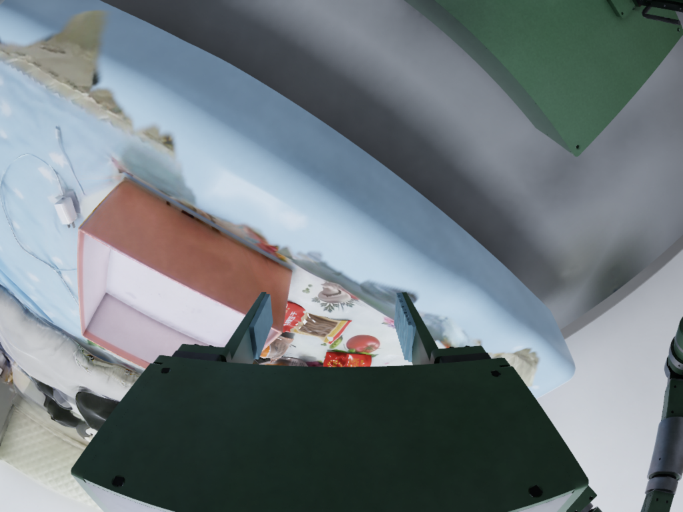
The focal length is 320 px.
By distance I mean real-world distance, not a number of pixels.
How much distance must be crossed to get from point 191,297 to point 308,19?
0.669m

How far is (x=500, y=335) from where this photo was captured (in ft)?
1.950

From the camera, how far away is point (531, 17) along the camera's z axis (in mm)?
389

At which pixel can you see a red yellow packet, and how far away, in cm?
[311,323], 54.8 cm

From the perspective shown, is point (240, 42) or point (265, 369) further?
point (240, 42)

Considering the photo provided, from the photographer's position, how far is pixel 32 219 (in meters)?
0.398

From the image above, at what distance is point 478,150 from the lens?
2.685 ft

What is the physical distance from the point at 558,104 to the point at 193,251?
706 millimetres

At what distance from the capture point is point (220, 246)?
1.347ft

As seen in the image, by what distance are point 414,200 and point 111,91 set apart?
22.21 inches

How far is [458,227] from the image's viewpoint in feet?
2.405

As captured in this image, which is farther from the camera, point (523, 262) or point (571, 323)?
point (571, 323)

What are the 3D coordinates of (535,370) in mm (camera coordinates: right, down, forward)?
(531, 313, 724)

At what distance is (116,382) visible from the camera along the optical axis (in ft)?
2.220

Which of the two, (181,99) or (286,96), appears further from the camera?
(286,96)

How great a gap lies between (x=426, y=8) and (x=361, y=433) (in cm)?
68.5

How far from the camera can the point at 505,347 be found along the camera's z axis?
633 millimetres

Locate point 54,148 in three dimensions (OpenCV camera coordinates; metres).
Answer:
(-0.425, -0.159, 0.317)

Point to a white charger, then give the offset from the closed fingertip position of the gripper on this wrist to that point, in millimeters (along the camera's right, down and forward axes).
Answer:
(65, 212), offset (-428, -105, 151)
